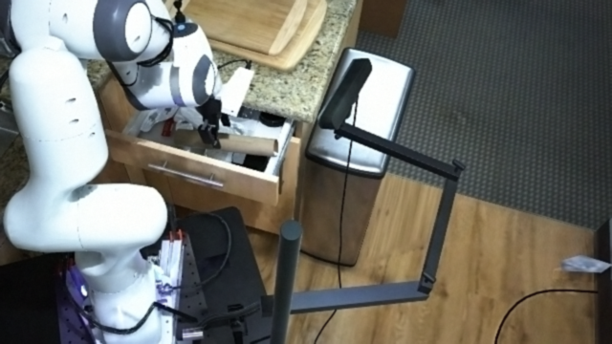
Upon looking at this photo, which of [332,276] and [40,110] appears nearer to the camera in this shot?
[40,110]

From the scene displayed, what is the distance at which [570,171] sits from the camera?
2458 mm

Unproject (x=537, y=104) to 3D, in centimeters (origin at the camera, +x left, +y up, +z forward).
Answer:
(-111.8, 32.5, 267.3)

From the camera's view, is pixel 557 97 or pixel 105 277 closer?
pixel 105 277

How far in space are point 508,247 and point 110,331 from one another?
166.0cm

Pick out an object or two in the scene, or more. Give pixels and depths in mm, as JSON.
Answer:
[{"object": "open wooden drawer", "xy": [241, 180], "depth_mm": 1401}, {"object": "wooden cutting board", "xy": [317, 18], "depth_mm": 1621}, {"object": "brown cardboard tube", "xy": [185, 139], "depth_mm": 1466}]

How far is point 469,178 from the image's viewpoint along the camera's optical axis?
2.402m

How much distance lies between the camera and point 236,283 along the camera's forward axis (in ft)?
4.217

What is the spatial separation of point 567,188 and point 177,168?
5.760 ft

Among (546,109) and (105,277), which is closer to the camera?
(105,277)

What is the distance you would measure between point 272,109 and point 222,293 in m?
0.490

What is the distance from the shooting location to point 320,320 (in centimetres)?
200.5

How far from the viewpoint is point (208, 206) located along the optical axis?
2.056 metres

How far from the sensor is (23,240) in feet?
2.859

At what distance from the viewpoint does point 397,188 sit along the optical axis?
2347mm

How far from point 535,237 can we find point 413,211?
19.67 inches

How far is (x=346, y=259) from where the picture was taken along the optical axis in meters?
2.085

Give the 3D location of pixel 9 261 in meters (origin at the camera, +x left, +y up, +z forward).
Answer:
(0.717, -0.216, 1.339)
